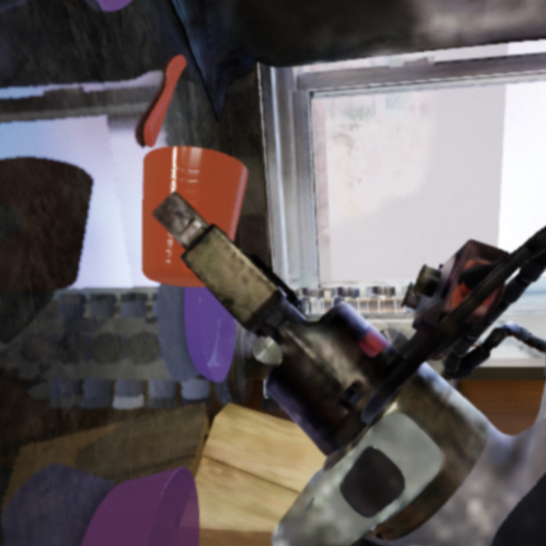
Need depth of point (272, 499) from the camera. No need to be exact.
0.48 m

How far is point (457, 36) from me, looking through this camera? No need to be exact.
0.58 m

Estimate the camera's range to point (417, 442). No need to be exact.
0.23 m

